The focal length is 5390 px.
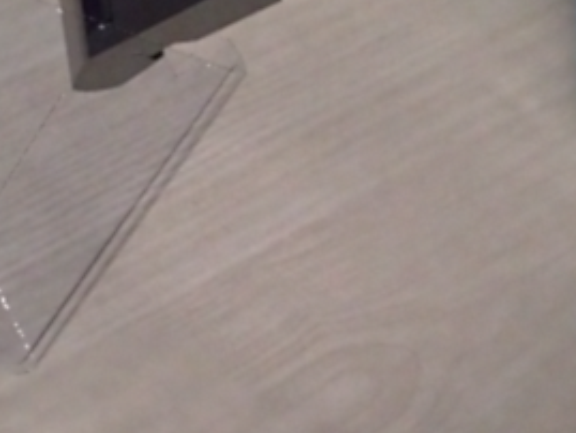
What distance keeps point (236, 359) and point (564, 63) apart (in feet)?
0.850

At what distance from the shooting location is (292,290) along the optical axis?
4.696ft

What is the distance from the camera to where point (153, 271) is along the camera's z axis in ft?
4.603

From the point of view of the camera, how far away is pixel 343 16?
5.145 ft

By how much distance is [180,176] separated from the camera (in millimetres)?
1448

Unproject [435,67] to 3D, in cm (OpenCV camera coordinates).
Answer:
(4.3, -4.3, 157.2)

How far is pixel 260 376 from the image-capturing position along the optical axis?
1389 millimetres

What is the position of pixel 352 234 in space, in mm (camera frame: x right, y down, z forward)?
(18, 5, 1471)

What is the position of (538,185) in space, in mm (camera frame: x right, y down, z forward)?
(72, -9, 1548)

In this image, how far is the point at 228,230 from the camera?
1.439m

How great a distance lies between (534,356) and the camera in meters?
1.469

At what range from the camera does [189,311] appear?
1396 mm

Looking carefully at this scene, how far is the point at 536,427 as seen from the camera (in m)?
1.440
